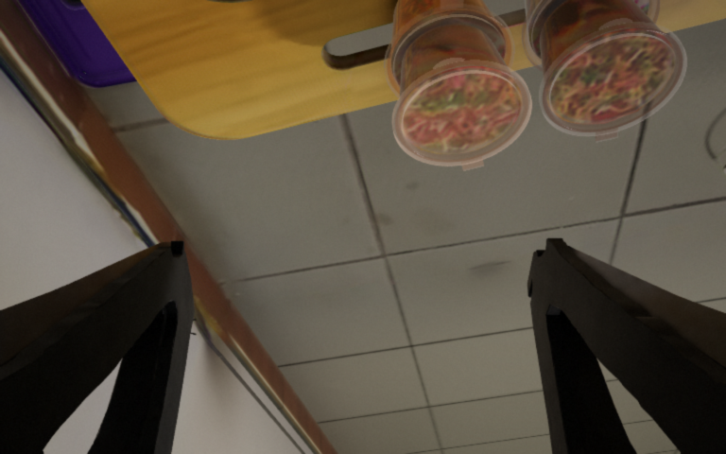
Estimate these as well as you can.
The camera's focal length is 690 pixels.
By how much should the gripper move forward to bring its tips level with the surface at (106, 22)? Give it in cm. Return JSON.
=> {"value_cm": 18.8}
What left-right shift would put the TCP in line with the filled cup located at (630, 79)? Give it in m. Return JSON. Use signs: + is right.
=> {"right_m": 0.102}
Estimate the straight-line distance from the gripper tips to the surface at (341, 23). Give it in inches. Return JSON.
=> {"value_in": 7.9}
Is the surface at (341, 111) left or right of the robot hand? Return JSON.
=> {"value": "left"}
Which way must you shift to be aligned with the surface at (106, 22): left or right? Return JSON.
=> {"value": "left"}
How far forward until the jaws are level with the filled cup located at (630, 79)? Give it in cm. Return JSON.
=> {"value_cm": 14.4}
